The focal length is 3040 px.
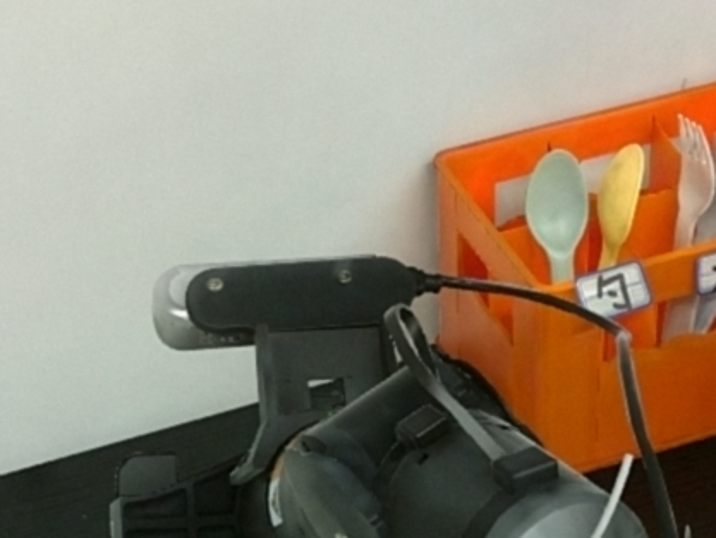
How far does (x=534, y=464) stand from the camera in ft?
2.84

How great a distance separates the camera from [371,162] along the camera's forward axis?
1.56m

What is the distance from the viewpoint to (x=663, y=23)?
1587 mm

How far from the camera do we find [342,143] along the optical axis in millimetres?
1542

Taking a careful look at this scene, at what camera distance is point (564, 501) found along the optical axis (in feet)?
2.81

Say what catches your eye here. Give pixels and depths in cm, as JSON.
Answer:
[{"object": "green spoon", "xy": [558, 207], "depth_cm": 153.5}]

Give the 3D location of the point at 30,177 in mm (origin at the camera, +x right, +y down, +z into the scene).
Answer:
(-159, -44, 1472)

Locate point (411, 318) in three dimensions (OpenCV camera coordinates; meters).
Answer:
(0.016, 0.015, 0.924)

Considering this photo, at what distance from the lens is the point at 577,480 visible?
34.38 inches

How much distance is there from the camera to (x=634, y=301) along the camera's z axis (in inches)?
58.38

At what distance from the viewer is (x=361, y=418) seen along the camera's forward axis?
92.8cm
